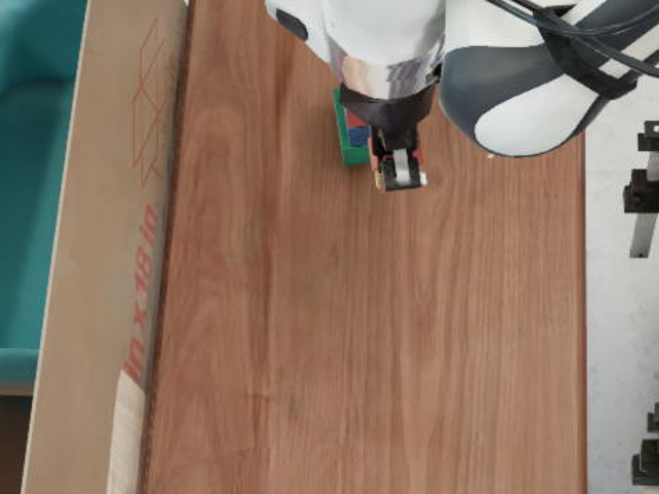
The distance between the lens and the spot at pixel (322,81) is 1.78 m.
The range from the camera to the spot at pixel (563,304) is 1.67 m.
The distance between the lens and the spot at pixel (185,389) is 1.65 m.
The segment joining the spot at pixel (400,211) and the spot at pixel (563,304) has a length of 0.16 m.
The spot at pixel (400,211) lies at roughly 1.72 m from the camera.
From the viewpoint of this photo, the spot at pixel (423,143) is 1.75 m away.
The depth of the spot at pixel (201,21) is 1.81 m.
